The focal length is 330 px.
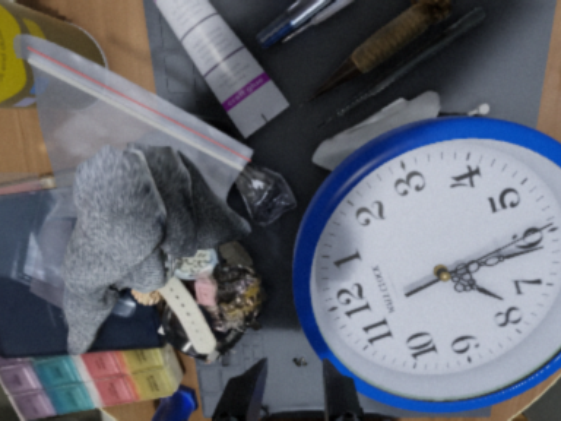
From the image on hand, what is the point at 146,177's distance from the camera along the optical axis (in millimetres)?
207

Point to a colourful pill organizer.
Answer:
[27, 385]

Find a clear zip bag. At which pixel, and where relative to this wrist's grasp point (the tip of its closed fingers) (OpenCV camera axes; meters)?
(92,117), offset (-0.120, -0.139, 0.031)

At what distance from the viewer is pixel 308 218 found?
238 mm

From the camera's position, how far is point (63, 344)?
1.009 feet

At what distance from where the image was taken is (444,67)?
0.247 metres

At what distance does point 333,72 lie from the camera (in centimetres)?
25.1

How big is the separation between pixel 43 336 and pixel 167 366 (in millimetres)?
106

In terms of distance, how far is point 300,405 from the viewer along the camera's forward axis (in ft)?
1.131

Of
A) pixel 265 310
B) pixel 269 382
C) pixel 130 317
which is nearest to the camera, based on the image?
pixel 130 317

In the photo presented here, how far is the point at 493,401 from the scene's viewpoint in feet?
0.857

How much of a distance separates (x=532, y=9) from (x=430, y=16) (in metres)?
0.083

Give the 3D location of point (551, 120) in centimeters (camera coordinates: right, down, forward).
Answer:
(21.9, -7.3, 25.0)

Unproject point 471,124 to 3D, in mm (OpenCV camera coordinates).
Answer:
(125, -56, 207)

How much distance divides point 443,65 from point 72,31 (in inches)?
10.63

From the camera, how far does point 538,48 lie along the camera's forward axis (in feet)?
0.774

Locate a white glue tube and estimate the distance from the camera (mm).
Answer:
(253, 104), 259 mm

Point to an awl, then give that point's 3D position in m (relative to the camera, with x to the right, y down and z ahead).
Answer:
(437,9), at (0.109, -0.138, 0.220)

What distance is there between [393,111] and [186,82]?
0.541 feet

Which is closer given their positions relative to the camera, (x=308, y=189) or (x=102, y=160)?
(x=102, y=160)

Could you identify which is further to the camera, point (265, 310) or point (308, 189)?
point (265, 310)
